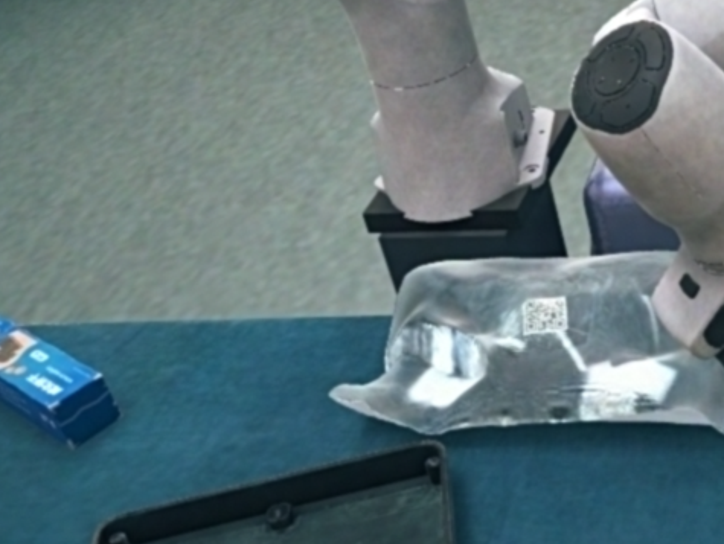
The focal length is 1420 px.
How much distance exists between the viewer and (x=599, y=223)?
138.1 cm

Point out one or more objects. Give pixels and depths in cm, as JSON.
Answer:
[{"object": "blue cookie box", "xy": [72, 395], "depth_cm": 127.6}, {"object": "clear plastic bag", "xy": [491, 334], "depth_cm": 113.9}]

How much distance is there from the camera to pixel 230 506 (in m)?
1.12

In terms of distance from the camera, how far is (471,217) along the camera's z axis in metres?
1.41

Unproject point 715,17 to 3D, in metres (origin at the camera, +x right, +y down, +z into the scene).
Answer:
(0.206, -0.149, 0.820)

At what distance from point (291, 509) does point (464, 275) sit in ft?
0.84

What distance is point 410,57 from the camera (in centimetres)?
133.7

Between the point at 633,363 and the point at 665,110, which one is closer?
the point at 665,110

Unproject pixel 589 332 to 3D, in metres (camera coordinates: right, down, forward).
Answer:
(0.177, 0.047, 1.096)

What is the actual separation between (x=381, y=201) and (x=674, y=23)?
66.1 centimetres

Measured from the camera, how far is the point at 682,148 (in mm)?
767

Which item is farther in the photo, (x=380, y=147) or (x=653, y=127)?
(x=380, y=147)

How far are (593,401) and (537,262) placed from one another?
0.641 ft

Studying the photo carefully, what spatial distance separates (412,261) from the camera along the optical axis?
1458 millimetres

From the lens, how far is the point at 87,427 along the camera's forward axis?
4.234 feet

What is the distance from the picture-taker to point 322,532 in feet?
3.56

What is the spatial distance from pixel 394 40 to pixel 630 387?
44.5 centimetres
